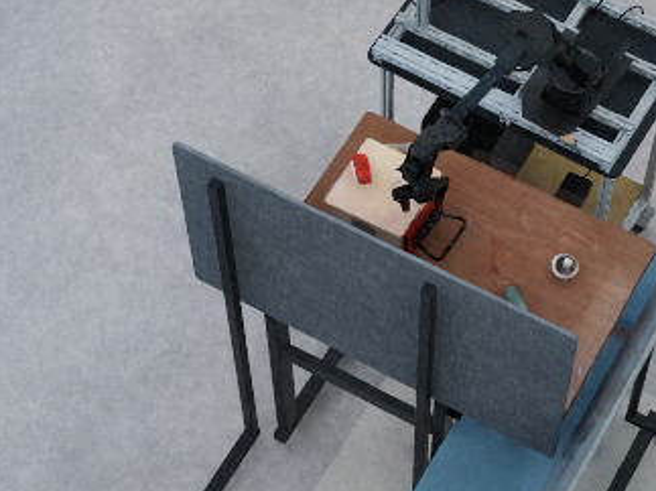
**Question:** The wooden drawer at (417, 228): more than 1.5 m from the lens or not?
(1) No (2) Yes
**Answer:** 2

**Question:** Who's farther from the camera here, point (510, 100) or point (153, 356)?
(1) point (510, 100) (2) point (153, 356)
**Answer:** 2

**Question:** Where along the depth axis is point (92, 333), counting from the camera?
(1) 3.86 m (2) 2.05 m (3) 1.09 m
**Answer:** 1

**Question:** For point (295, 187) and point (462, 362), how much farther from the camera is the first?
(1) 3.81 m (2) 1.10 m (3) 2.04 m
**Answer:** 2

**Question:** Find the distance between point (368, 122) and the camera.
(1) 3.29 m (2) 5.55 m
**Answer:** 1

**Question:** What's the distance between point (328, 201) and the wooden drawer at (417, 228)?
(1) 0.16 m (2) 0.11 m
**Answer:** 1

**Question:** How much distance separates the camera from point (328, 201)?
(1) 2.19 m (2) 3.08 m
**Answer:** 2

